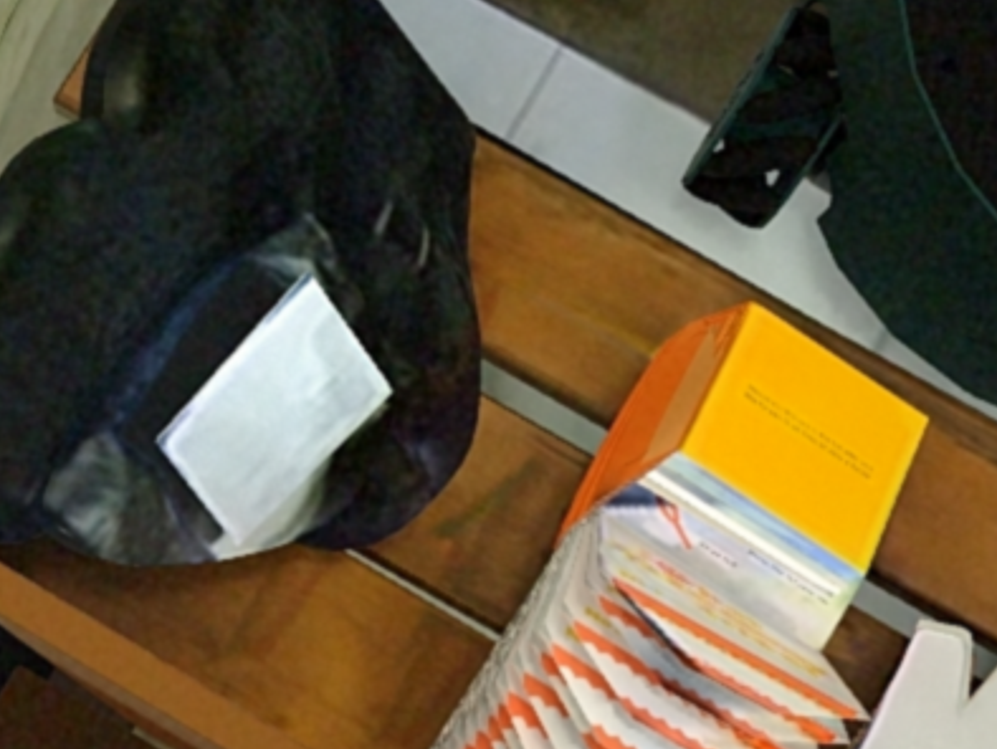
What's the real length of the white paper packet, longest dimension? Give it in cm. Tell me briefly. Measured along its longest side, the white paper packet is about 9.4 cm.
